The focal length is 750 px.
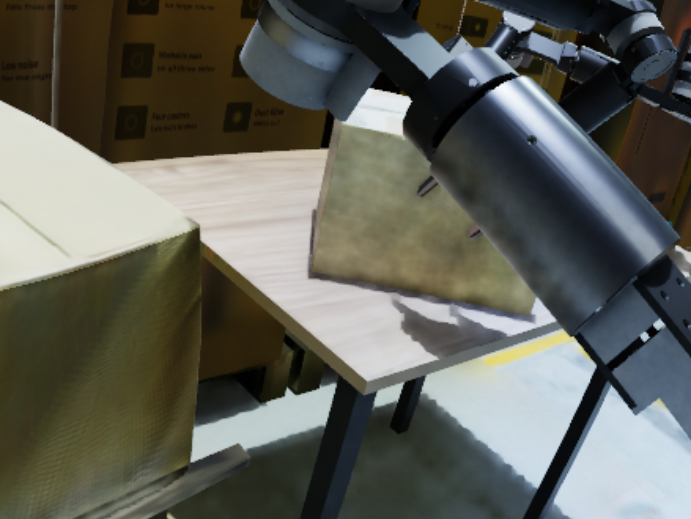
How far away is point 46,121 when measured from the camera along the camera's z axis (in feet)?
3.702

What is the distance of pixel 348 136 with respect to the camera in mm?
852

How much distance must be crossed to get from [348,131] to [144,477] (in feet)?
1.437

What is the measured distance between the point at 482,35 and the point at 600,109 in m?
1.181

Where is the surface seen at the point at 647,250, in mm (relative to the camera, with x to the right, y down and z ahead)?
(157, -7, 371)

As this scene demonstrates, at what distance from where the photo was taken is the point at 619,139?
2595 millimetres

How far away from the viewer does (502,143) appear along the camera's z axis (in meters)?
0.400

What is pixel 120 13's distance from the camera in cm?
116.4

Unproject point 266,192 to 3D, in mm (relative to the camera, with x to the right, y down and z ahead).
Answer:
(-118, -102, 1139)

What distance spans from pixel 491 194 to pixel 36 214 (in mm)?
383

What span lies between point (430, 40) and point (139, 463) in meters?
0.466

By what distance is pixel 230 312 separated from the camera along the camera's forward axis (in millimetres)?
1651

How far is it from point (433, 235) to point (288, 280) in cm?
18.2

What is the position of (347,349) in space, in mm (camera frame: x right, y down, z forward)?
(2, 94, 784)

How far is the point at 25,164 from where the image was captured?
26.72 inches

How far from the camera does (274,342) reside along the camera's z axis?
1.797 m

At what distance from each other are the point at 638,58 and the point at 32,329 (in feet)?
1.854

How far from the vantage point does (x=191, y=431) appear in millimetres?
721
